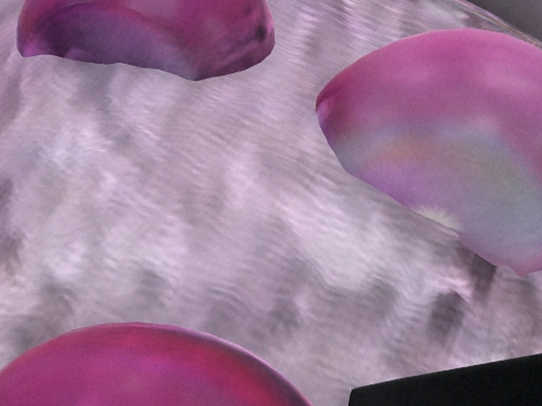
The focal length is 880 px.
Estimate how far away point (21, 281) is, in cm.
12.2
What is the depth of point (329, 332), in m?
0.12
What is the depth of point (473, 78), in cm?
13.6
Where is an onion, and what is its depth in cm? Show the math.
Location: (497, 158)
Endpoints: (416, 212), (525, 42)
Apparent size = sqrt((525 - 416)^2 + (212 - 42)^2) = 202 px
Real size ≈ 3.3 cm
Depth = focal length * real size / apparent size = 880 * 3.3 / 202 = 14.4 cm
